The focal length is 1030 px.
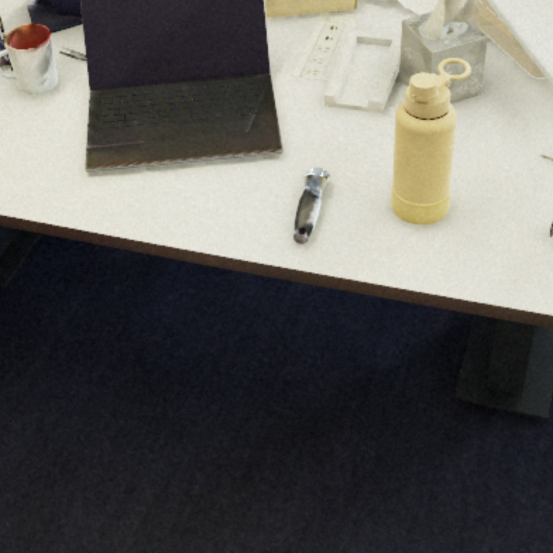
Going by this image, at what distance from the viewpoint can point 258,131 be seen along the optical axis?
1798mm

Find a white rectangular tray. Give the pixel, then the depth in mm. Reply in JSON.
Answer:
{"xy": [364, 79], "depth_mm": 1894}

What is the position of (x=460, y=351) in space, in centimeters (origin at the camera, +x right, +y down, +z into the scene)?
(42.3, 17.1, 242.2)

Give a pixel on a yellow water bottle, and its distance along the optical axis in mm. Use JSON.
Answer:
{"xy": [425, 119], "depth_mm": 1506}

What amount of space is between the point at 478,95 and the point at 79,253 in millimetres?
1234

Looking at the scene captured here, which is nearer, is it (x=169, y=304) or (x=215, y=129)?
(x=215, y=129)

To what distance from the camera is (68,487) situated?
2.214 metres

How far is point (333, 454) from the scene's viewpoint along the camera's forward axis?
2.248 meters

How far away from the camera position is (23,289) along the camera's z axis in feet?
8.529

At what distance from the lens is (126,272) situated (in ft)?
8.618

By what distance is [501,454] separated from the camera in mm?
2237

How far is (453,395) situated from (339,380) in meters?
0.254

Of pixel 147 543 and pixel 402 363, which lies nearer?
pixel 147 543

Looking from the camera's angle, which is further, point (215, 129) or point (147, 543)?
point (147, 543)

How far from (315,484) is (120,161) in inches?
33.28

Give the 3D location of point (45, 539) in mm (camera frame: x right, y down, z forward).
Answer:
(-472, 534, 2134)

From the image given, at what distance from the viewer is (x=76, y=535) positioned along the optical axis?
2.139 m

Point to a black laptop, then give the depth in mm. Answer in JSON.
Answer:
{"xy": [164, 51], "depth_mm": 1896}

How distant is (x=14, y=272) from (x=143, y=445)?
642mm

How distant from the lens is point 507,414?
2.305 meters
